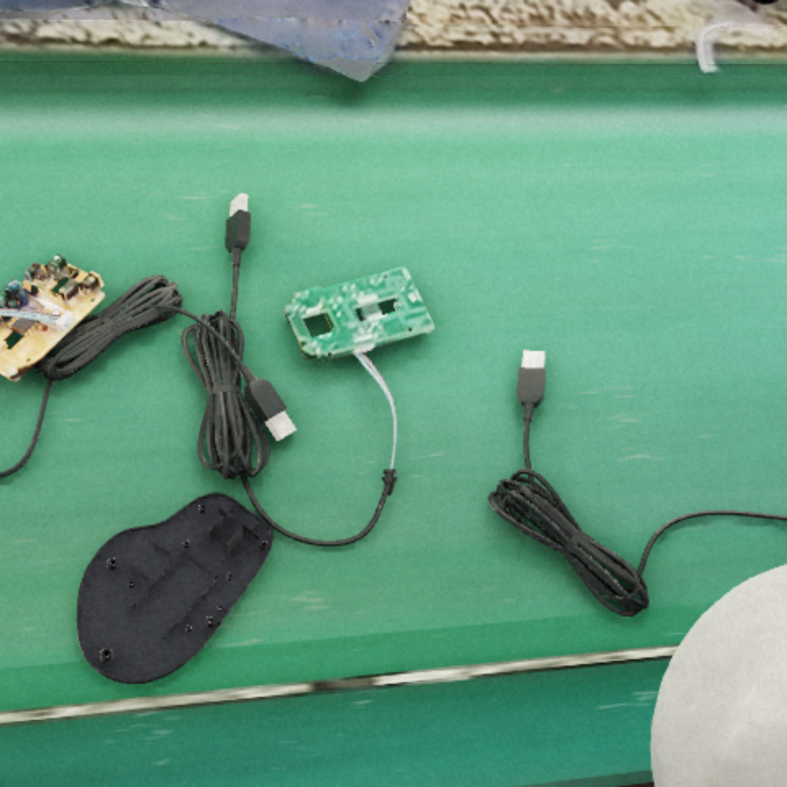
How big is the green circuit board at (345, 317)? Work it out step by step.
Actual span ≈ 7.6 cm
Opposite edges: (295, 331), (421, 297)
Span in pixels = sqrt((421 - 295)^2 + (331 - 297)^2) = 131 px
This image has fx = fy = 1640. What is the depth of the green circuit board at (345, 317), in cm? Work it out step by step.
Distance from the camera = focal length * actual span / span in pixels = 1640 * 7.6 / 131 = 95.1 cm
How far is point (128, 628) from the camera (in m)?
0.815
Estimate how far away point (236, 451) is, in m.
0.861
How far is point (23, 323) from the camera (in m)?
0.867
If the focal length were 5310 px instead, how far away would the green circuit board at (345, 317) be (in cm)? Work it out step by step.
Distance from the camera = focal length * actual span / span in pixels = 5310 * 7.6 / 131 = 308.1 cm
